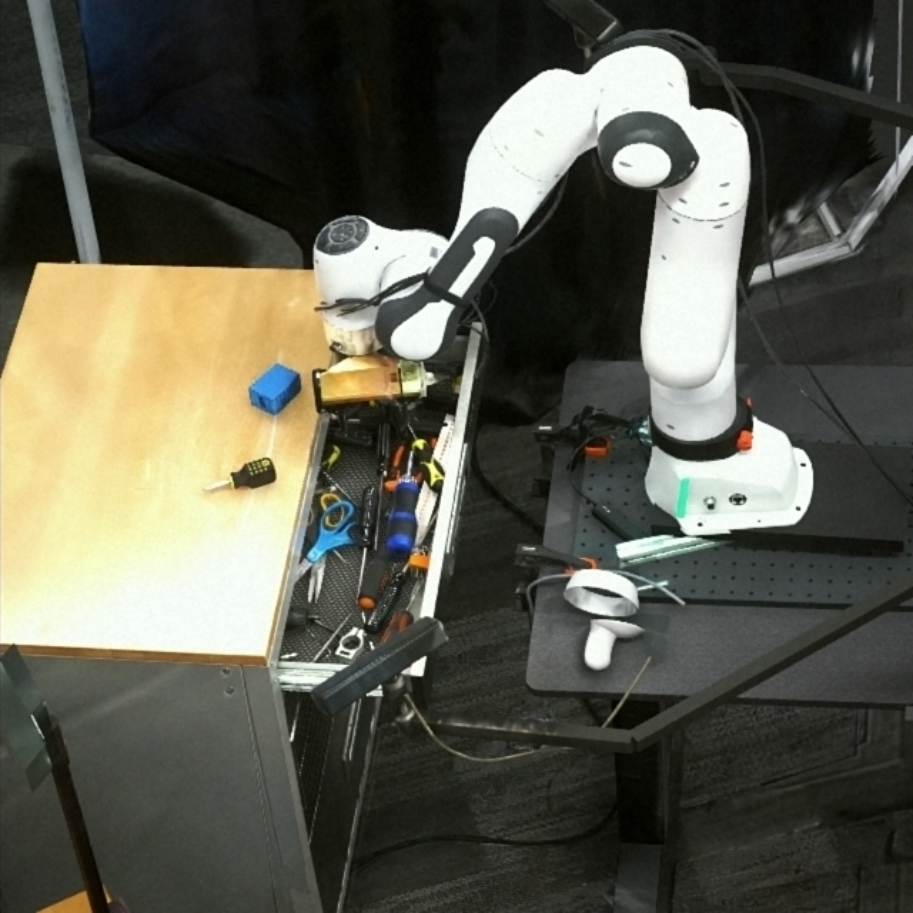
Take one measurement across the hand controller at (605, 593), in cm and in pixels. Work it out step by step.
Real span ≈ 9.5 cm
Endpoints: (568, 584), (639, 602)
Apparent span = √((639 - 568)² + (602 - 584)²) = 73 px
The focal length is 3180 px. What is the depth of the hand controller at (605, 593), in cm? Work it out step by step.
Distance = focal length × real span / apparent span = 3180 × 9.5 / 73 = 413.8 cm
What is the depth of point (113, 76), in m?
4.74
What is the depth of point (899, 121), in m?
4.28
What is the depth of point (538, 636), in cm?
415.7
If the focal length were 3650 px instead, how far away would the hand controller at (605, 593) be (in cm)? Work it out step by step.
Distance = focal length × real span / apparent span = 3650 × 9.5 / 73 = 475.0 cm
